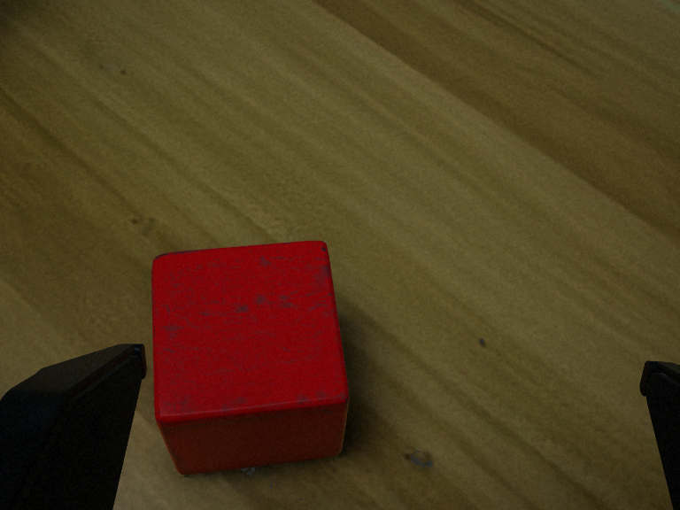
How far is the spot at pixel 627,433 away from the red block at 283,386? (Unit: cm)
about 9.7 cm
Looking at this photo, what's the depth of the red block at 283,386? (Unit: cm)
about 16.9 cm
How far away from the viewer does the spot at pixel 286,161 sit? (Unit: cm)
about 24.9 cm
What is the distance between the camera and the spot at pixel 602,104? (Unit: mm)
about 267 mm
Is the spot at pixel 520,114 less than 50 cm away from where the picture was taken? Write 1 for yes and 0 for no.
1
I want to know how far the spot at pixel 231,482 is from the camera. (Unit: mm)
about 198 mm
